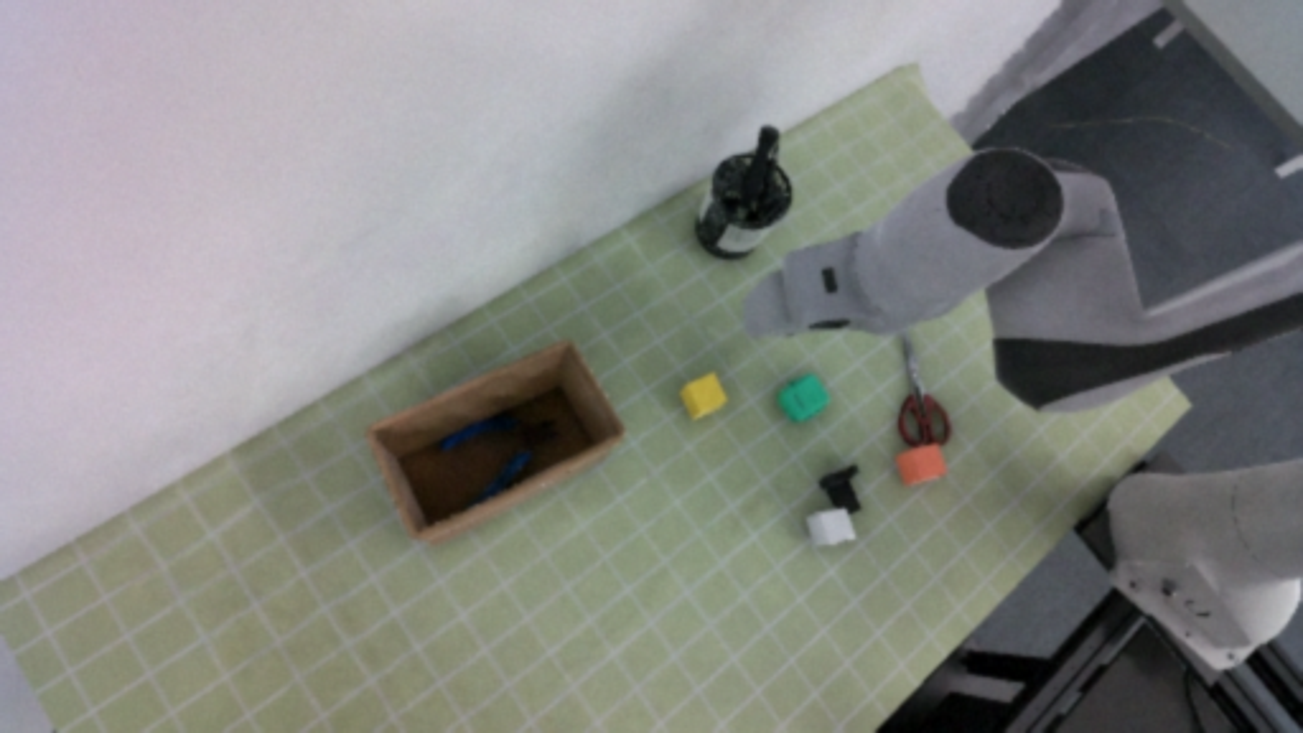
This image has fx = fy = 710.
Q1. The brown cardboard box at (426, 510) or the red handled scissors at (912, 365), which one's closer? Answer in a sentence.
A1. When the red handled scissors at (912, 365) and the brown cardboard box at (426, 510) are compared by distance to the camera, the closer is the brown cardboard box.

Q2. Checking: how far is the black bracket at (838, 479) from my camera right now? Measure in cm. Answer in a sentence.
A2. Looking through the camera, the black bracket at (838, 479) is about 78.2 cm away.

Q3. What does the brown cardboard box at (426, 510) measure lengthwise? Measure in cm. Answer in a sentence.
A3. Tip to tip, the brown cardboard box at (426, 510) measures about 19.5 cm.

